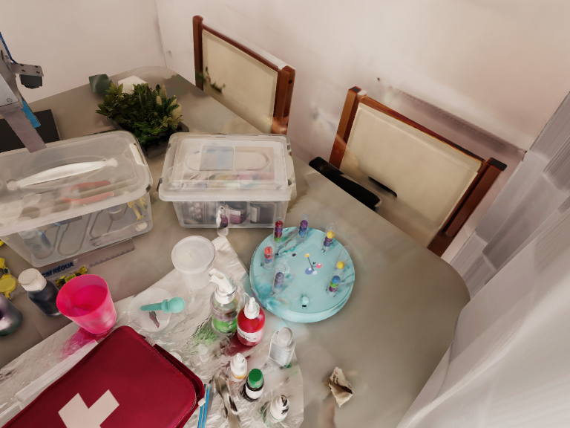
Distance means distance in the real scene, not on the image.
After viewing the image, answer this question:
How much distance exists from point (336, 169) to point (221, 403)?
0.564 meters

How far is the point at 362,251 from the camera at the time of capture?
69.7 cm

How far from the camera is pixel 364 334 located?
589mm

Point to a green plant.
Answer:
(144, 117)

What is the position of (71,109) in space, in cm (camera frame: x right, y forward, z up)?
(-53.6, 90.3, 26.2)

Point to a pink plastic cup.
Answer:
(96, 305)

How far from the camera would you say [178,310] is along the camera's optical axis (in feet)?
1.752

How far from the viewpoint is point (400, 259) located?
0.693 metres

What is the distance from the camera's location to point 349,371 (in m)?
0.549

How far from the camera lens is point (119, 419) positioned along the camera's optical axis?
398mm

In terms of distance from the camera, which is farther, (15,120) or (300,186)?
(300,186)

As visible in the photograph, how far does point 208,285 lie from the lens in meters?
0.620

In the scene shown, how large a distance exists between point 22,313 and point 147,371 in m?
0.275

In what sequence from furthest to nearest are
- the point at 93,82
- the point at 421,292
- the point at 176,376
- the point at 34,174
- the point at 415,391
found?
1. the point at 93,82
2. the point at 421,292
3. the point at 34,174
4. the point at 415,391
5. the point at 176,376

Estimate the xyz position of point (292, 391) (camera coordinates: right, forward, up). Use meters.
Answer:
(0.011, 0.523, -0.257)

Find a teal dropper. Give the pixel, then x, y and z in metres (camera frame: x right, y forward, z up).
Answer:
(177, 302), at (-0.159, 0.533, -0.130)

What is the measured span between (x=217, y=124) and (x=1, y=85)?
52.8 cm

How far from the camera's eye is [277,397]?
0.463m

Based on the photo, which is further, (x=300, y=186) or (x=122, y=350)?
(x=300, y=186)

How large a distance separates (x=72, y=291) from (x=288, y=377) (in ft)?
1.117
